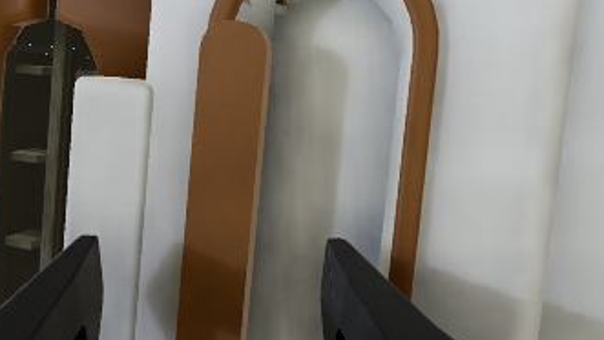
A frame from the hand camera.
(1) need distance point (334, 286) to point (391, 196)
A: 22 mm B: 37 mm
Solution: A
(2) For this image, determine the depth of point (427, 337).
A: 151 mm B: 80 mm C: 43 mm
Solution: B
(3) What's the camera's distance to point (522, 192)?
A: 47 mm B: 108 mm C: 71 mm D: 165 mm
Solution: B
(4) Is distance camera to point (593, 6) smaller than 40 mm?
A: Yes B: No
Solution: B
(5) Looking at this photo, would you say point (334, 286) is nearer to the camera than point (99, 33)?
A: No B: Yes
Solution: B
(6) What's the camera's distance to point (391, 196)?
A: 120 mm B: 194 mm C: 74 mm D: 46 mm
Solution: A
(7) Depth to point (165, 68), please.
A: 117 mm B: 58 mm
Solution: A
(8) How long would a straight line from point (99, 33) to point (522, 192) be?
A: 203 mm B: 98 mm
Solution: B
